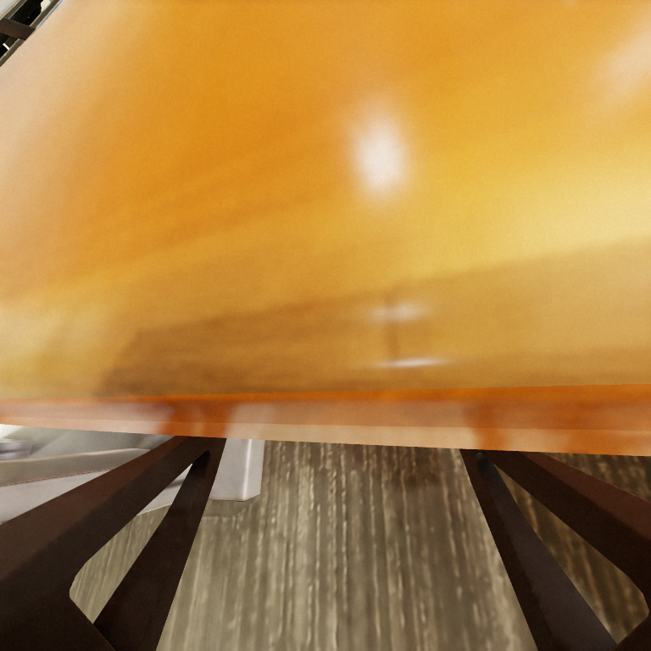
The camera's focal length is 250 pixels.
Can you tell how far the spot at pixel (525, 581) is from the camera?
A) 5 cm
B) 7 cm
B)
how far between the orange box seen at (494, 441) and the spot at pixel (592, 575)
A) 40 cm
B) 22 cm
C) 74 cm
A)
In this picture, how far from the camera is the orange box seen at (494, 441)? Round it.
3 cm
